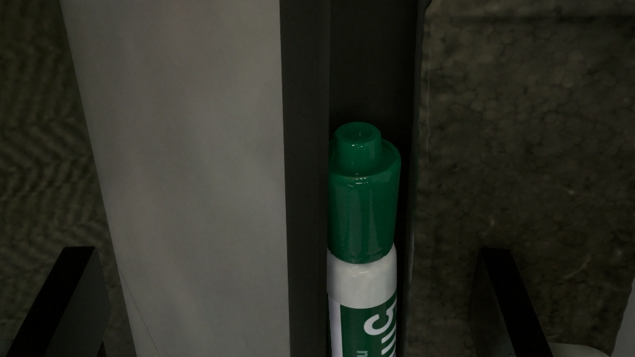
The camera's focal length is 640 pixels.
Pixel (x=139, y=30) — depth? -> Its depth is about 0.563 m.
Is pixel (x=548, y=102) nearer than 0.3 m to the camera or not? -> yes
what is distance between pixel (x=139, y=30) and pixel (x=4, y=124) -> My estimate is 0.538 m.
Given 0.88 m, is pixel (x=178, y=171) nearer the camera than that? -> yes
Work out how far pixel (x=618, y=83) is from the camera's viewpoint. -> The camera is 0.118 m from pixel (x=618, y=83).
